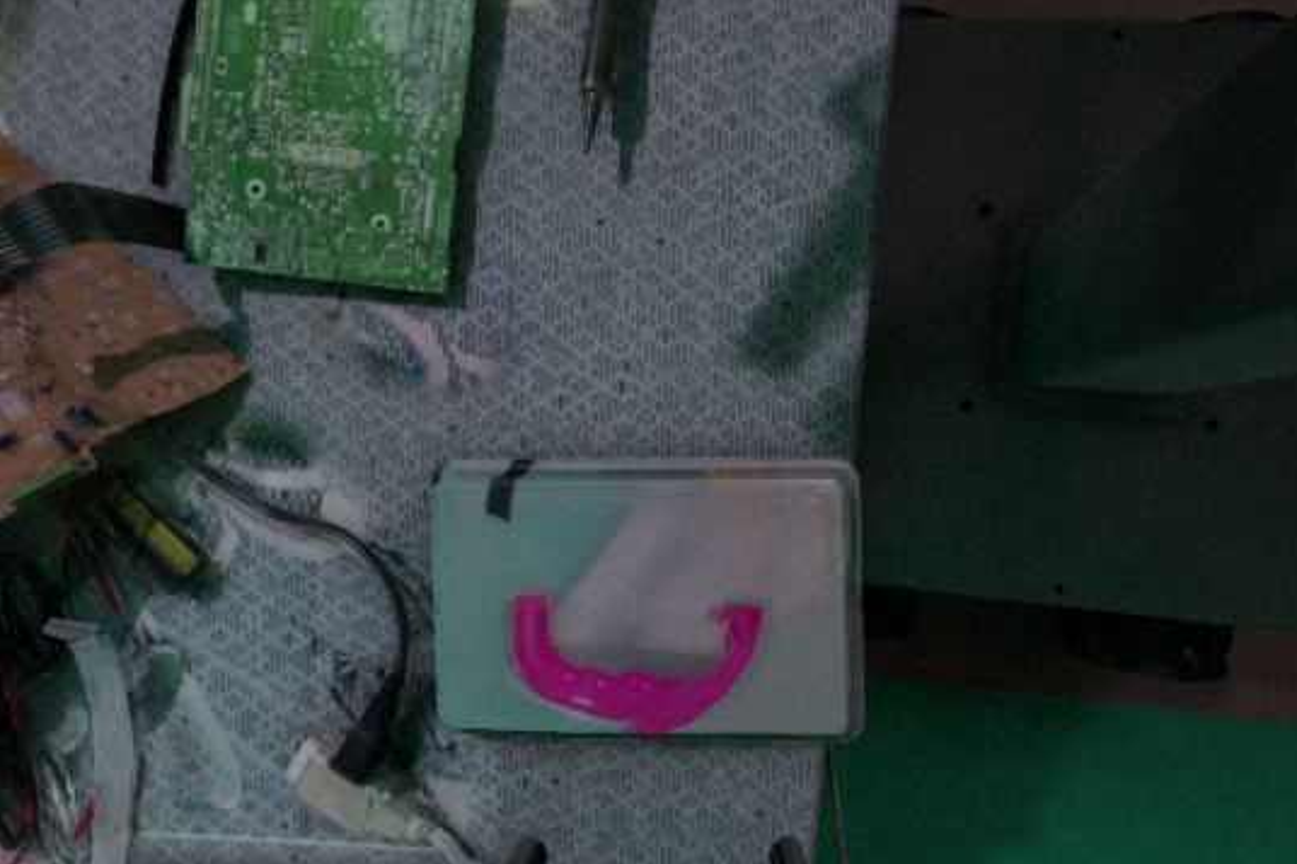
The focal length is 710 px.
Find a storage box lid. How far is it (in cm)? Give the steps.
Pixel: (538, 555)
Endpoints: (433, 600), (860, 600)
Span in the image = 860 - 433 = 427 px
Actual span ~ 16.7 cm
Distance = focal length * actual span / span in the image = 710 * 16.7 / 427 = 27.8 cm
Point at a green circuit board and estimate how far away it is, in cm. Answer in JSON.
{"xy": [359, 182], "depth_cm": 29.2}
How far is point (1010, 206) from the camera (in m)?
0.679
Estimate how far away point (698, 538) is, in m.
0.270
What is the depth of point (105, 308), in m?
0.307
